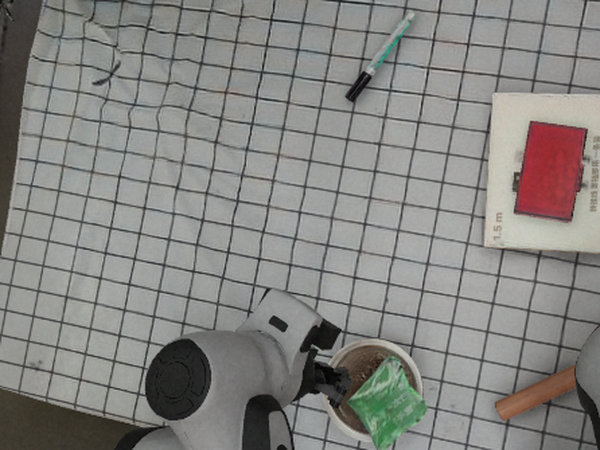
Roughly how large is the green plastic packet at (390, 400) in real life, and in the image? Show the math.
Physical size ≈ 8.3 cm
Endpoints: (360, 420), (411, 387)
Size in the image = √((411 − 360)² + (420 − 387)²) = 61 px
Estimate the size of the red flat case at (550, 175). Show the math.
Physical size ≈ 12.0 cm
Endpoints: (544, 218), (559, 125)
Size in the image = √((559 − 544)² + (218 − 125)²) = 94 px
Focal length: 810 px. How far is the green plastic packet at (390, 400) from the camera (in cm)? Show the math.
Depth = focal length × physical size / size in the image = 810 × 8.3 / 61 = 110.2 cm
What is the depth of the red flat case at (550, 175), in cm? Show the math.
Depth = focal length × physical size / size in the image = 810 × 12.0 / 94 = 103.4 cm
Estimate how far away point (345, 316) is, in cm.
112.5
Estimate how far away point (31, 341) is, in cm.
122.6
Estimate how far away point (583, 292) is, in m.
1.06
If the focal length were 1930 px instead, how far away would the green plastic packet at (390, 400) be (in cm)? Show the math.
Depth = focal length × physical size / size in the image = 1930 × 8.3 / 61 = 262.6 cm
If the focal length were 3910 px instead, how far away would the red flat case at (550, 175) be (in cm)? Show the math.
Depth = focal length × physical size / size in the image = 3910 × 12.0 / 94 = 499.1 cm
